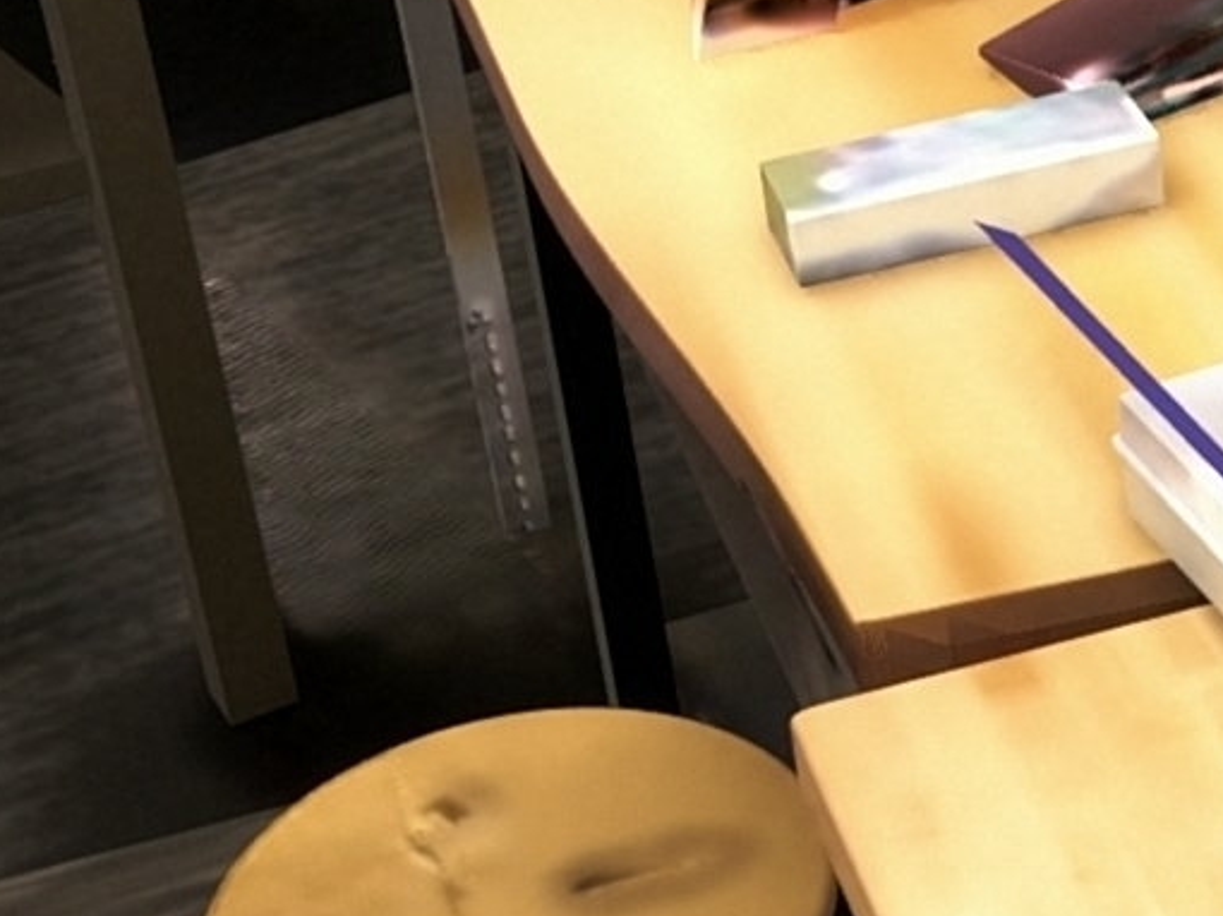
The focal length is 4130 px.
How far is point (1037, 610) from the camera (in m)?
1.803
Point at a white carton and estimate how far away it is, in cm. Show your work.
Location: (1087, 130)
Opposite edges: (768, 227), (1158, 138)
Apparent span = √((1158 − 768)² + (227 − 138)²) = 400 px
True span ≈ 20.0 cm
Depth = focal length × true span ÷ apparent span = 4130 × 20.0 ÷ 400 = 206.5 cm
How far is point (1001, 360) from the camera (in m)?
1.969
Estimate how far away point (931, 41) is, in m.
2.278
